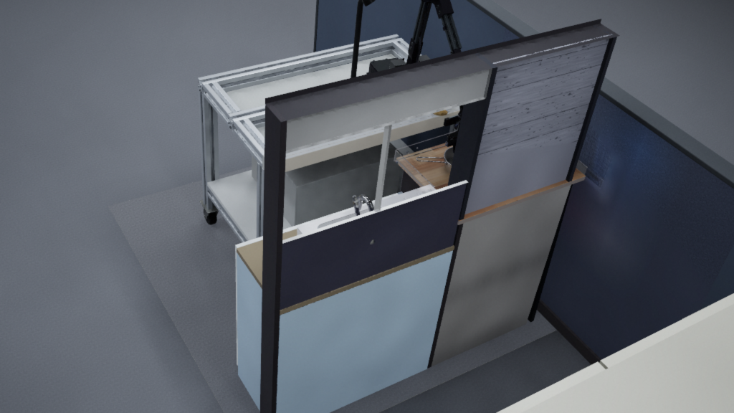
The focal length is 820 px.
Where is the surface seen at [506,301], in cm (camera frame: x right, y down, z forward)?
(37.9, 25.8, 221.9)

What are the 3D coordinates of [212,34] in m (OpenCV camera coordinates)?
(-0.664, -0.741, 3.507)

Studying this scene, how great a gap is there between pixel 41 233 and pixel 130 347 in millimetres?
550

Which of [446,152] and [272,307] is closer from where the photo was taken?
[272,307]

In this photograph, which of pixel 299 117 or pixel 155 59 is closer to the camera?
pixel 299 117

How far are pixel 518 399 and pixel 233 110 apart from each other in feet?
3.52

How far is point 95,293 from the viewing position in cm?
230.1

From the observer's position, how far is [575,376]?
1.30 metres

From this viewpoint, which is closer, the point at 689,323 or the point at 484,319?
the point at 689,323

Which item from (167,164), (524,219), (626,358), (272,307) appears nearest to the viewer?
(626,358)

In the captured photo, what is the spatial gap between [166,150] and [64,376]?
995 mm

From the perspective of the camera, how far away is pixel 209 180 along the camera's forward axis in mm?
2424

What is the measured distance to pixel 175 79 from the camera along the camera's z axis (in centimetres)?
319.8

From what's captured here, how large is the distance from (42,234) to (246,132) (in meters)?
0.83

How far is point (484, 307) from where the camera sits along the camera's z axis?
85.58 inches

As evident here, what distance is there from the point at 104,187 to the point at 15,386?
0.80 m

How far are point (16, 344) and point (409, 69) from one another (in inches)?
51.51

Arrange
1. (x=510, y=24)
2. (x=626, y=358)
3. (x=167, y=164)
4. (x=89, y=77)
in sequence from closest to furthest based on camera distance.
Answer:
(x=626, y=358) < (x=510, y=24) < (x=167, y=164) < (x=89, y=77)

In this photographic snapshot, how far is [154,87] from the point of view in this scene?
314.1 centimetres

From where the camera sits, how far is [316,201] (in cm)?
227.2

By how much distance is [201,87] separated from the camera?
2239 mm

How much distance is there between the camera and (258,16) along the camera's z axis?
3.67 m

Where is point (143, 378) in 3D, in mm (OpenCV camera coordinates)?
(-575, 442, 2092)
